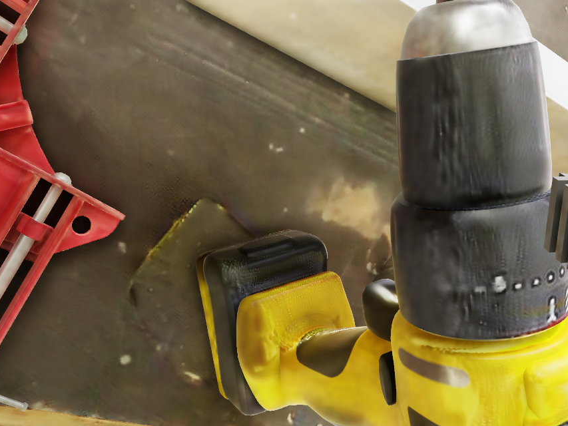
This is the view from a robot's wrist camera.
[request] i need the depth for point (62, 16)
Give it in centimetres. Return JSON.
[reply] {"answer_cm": 29.1}
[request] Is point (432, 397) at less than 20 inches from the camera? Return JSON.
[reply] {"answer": true}
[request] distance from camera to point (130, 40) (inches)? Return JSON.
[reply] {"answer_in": 12.1}
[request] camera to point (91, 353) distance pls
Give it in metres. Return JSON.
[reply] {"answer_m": 0.317}
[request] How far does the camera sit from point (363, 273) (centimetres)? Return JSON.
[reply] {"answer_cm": 39.1}
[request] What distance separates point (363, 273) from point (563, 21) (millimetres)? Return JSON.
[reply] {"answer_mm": 238}
